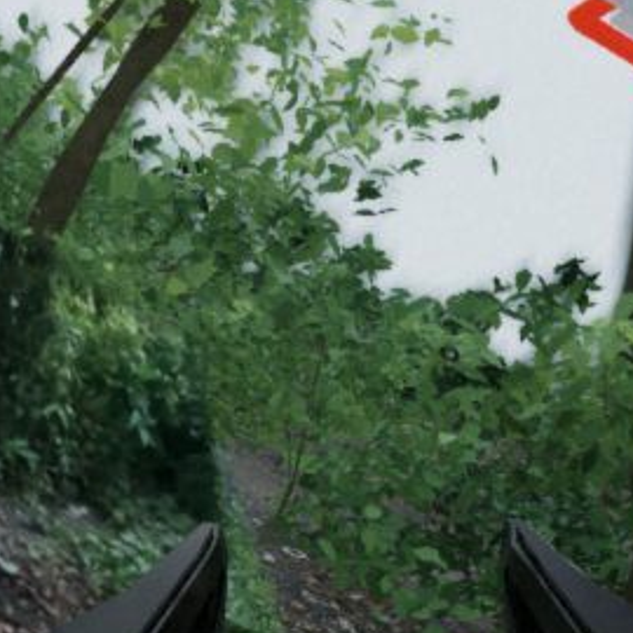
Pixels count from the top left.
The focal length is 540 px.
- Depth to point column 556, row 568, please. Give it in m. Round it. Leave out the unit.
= 0.09
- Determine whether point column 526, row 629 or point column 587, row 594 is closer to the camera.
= point column 587, row 594
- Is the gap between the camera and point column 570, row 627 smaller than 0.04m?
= no
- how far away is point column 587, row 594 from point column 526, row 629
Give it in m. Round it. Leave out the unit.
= 0.03
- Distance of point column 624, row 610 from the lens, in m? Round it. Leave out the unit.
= 0.07
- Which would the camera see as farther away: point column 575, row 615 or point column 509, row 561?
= point column 509, row 561
